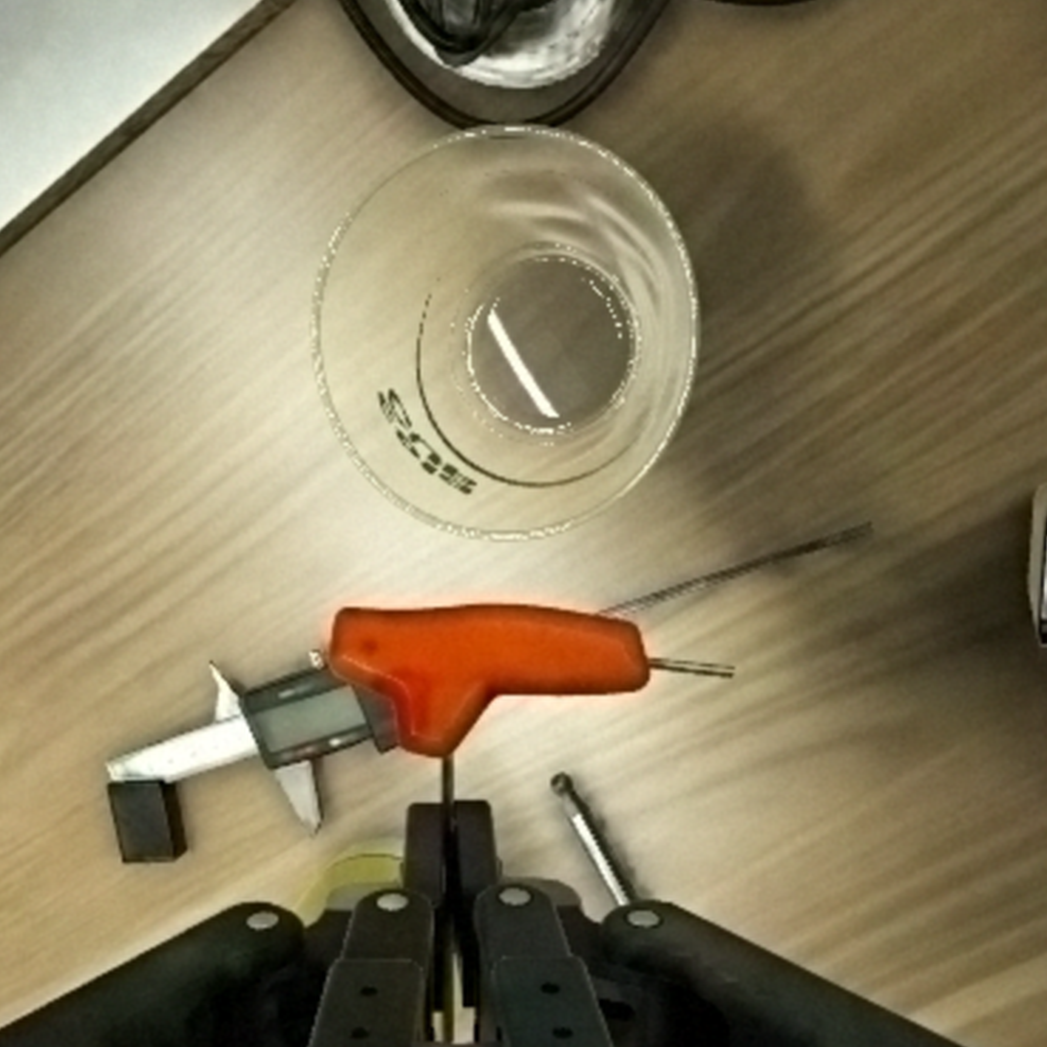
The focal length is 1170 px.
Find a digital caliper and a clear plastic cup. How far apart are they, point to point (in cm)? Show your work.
Digital caliper: at (322, 713), depth ≈ 41.7 cm
Clear plastic cup: at (469, 313), depth ≈ 38.2 cm
Offset in the image plane ≈ 14.1 cm
Depth offset = 41.7 - 38.2 = 3.5 cm
Distance = √(offset in the image plane² + depth offset²) = √(14.1² + 3.5²) = 14.5 cm
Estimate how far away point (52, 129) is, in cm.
38.2
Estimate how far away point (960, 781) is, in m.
0.388
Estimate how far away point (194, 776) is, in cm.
45.3
